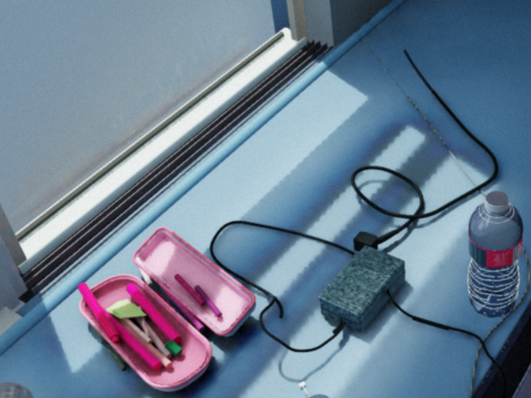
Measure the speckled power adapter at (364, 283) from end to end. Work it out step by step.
True size ~ 12.3 cm
Opposite edges: (334, 320), (389, 254)
Apparent size = sqrt((389 - 334)**2 + (320 - 254)**2) = 86 px
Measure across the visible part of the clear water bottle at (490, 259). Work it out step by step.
True size ~ 6.0 cm
Opposite edges: (471, 259), (517, 260)
Apparent size = sqrt((517 - 471)**2 + (260 - 259)**2) = 46 px
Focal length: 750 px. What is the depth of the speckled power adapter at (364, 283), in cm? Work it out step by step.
Distance from the camera = focal length * true size / apparent size = 750 * 12.3 / 86 = 107.3 cm
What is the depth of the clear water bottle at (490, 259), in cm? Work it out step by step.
Distance from the camera = focal length * true size / apparent size = 750 * 6.0 / 46 = 97.8 cm
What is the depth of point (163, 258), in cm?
112.4
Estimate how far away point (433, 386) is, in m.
0.927
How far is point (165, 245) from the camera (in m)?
1.136
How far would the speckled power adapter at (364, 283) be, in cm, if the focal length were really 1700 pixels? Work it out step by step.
Distance from the camera = focal length * true size / apparent size = 1700 * 12.3 / 86 = 243.1 cm
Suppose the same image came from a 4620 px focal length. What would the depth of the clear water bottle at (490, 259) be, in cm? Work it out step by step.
Distance from the camera = focal length * true size / apparent size = 4620 * 6.0 / 46 = 602.6 cm
